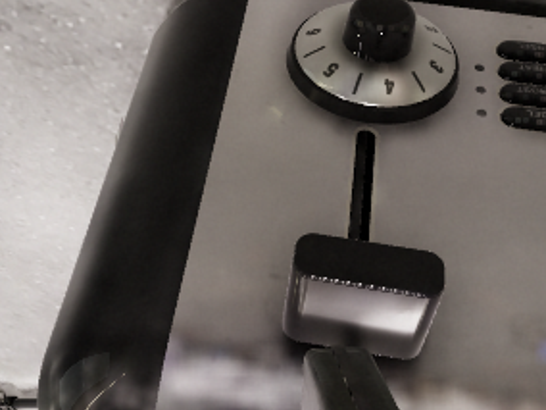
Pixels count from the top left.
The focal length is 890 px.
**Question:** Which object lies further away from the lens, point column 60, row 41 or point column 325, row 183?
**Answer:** point column 60, row 41

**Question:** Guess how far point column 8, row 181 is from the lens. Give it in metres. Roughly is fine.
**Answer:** 0.42

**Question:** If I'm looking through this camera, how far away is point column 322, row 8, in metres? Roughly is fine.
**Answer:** 0.29

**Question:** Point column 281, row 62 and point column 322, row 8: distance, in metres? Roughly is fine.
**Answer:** 0.03

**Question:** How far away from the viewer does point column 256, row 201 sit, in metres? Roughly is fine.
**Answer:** 0.24

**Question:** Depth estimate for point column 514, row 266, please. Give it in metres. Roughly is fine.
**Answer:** 0.23

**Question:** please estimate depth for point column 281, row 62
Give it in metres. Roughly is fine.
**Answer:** 0.27

